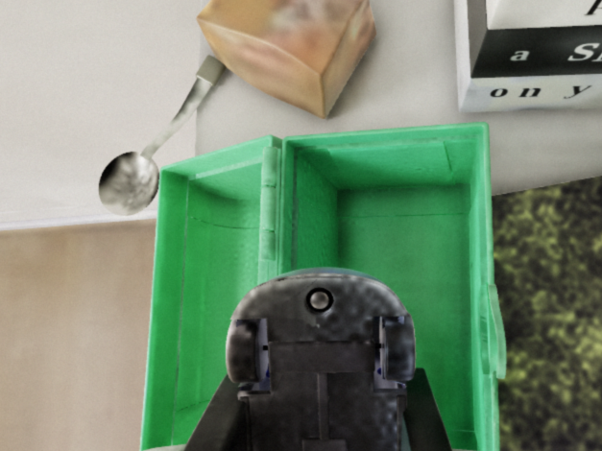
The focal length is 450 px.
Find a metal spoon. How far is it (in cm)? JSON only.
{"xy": [123, 175], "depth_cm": 23.9}
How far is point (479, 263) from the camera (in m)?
0.159
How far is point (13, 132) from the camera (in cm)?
49.4
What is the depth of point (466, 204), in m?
0.210
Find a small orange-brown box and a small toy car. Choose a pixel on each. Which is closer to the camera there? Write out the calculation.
Small orange-brown box: at (317, 33), depth ≈ 21.2 cm
Small toy car: at (336, 344), depth ≈ 8.2 cm
Comparison: 8.2 < 21.2
Closer to the camera: small toy car
